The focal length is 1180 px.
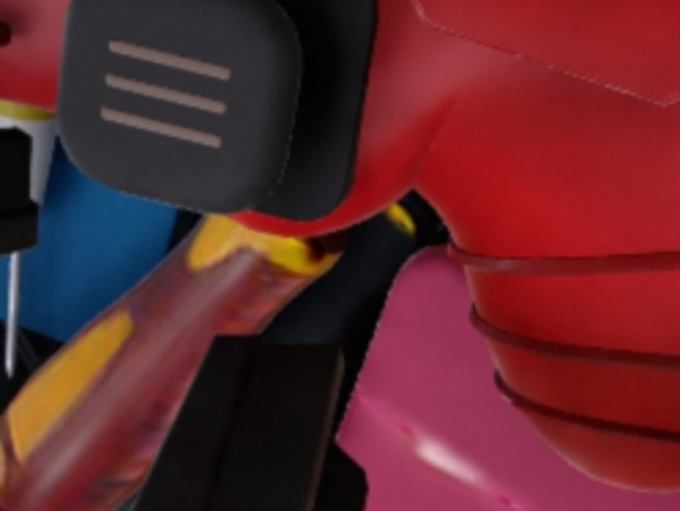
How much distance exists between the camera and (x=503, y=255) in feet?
0.365

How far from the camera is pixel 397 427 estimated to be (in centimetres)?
23.4

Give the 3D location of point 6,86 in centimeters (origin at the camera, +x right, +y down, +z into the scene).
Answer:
(-2.9, -1.5, 11.5)

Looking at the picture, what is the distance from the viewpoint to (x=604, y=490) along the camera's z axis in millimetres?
225

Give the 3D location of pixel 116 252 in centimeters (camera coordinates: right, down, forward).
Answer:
(-4.3, 0.0, 25.3)

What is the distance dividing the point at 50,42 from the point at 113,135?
0.070ft

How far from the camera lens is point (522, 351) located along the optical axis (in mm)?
120

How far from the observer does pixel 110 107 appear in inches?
3.60

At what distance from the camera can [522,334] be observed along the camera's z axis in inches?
4.70

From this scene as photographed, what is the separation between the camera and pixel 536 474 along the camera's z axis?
0.749ft

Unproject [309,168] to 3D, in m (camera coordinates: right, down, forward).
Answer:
(-0.002, -0.007, 0.101)

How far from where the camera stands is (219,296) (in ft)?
0.740

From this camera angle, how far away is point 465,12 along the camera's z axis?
0.306ft
